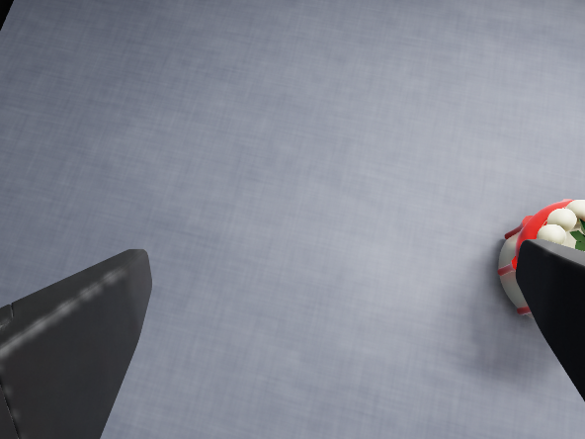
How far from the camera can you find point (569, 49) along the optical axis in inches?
12.14

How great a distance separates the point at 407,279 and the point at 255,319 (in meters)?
0.088

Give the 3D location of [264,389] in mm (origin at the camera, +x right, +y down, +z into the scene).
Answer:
(-15, 90, 247)

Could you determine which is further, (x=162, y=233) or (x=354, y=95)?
(x=354, y=95)

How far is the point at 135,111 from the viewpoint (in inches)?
11.64

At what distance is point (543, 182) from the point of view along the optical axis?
28.2 cm

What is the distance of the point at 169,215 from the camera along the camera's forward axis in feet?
0.903

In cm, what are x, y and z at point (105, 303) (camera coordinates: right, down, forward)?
(-3.5, 1.5, 8.5)

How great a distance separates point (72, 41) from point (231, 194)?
6.21 inches

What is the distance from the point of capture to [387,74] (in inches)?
11.94

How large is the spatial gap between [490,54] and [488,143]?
0.209 ft

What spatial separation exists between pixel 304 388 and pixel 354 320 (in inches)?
1.75

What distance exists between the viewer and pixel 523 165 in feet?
0.934

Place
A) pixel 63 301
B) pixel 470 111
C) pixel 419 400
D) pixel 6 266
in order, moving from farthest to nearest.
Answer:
pixel 470 111
pixel 6 266
pixel 419 400
pixel 63 301

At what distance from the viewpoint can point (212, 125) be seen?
29.3 centimetres

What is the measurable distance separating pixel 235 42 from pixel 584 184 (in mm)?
233

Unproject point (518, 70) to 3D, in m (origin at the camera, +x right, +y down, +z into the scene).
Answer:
(0.144, -0.095, 0.304)

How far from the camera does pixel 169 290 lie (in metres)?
0.262

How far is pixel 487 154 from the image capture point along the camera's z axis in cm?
28.7

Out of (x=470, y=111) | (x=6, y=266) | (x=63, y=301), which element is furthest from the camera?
(x=470, y=111)

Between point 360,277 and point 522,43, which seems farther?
point 522,43

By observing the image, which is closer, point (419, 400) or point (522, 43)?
point (419, 400)

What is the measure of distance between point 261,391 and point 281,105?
17.1 cm
